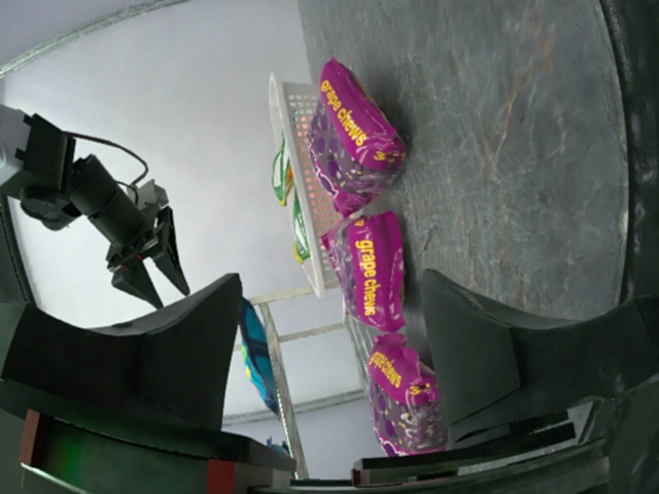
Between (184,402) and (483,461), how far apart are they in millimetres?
84

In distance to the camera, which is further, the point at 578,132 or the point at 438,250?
the point at 438,250

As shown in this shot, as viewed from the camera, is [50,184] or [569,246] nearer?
[569,246]

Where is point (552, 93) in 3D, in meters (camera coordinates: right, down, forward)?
(0.108, -0.075, 0.123)

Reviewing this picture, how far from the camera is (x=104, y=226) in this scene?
12.73 inches

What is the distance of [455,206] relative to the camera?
245 millimetres

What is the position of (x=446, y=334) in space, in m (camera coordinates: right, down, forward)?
(0.043, 0.033, 0.114)

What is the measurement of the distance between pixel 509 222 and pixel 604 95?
103mm

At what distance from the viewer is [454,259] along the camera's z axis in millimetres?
264

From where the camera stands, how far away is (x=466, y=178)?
221mm

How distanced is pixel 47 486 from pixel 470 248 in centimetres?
25.9

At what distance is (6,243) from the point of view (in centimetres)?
63.4

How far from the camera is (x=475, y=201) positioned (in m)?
0.217

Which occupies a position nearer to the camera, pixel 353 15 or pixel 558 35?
pixel 558 35

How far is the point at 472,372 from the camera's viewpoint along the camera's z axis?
0.090m

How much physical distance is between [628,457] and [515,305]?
12.2cm

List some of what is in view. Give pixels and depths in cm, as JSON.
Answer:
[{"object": "white plastic basket", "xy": [284, 89], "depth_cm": 44.0}, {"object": "purple candy bag", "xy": [337, 149], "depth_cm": 32.8}]

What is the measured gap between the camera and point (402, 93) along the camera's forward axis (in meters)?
0.287
